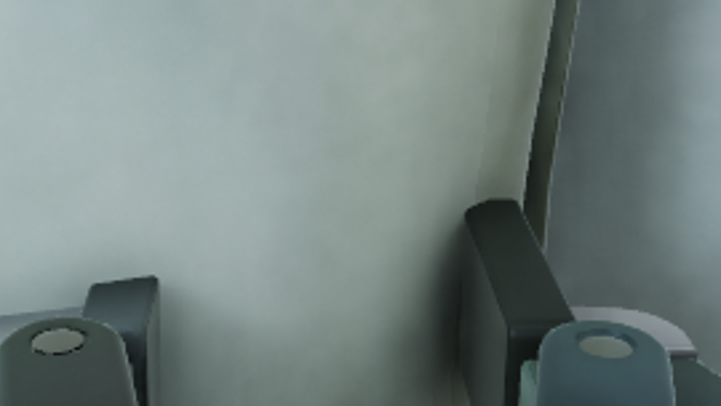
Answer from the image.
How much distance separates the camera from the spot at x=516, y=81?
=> 16.0 cm
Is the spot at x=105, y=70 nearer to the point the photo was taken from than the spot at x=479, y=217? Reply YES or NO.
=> YES
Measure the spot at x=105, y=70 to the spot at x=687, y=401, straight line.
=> 6.5 cm
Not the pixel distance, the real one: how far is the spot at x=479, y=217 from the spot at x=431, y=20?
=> 2.5 cm
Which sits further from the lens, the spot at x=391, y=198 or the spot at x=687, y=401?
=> the spot at x=391, y=198
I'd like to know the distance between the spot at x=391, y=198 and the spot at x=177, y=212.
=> 2.6 cm
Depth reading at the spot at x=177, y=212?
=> 13.7 cm
